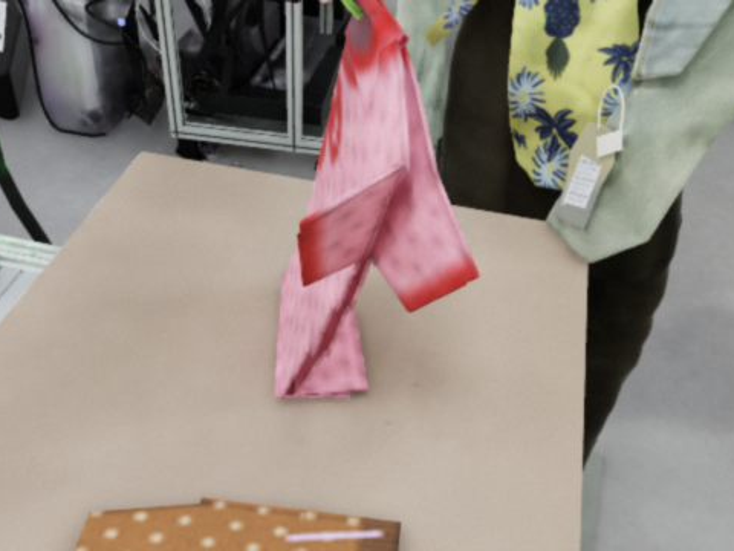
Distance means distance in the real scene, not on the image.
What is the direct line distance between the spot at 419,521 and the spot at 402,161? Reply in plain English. The distance is about 0.321 metres.
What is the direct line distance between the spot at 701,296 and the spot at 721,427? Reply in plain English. The distance is about 0.488 metres.
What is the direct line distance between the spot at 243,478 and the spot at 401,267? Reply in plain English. The distance is about 0.246 metres.
